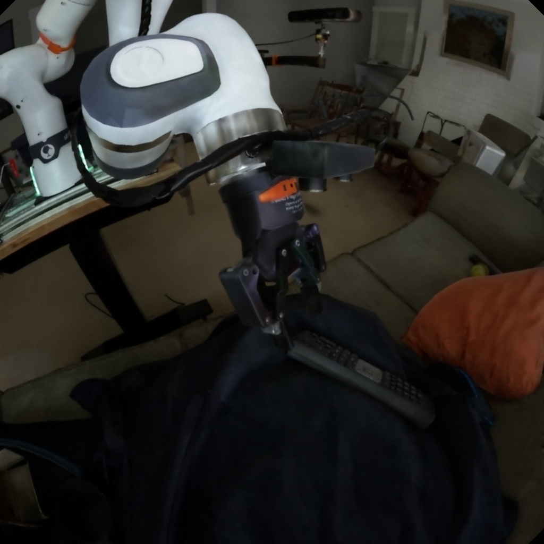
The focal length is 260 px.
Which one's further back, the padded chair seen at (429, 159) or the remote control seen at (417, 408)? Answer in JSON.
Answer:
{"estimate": "padded chair"}
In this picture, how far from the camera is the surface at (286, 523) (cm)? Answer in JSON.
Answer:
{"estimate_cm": 13.6}
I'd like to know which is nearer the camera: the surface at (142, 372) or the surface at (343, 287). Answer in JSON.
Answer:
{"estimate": "surface at (142, 372)"}
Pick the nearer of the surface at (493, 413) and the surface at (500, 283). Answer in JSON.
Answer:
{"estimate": "surface at (493, 413)"}
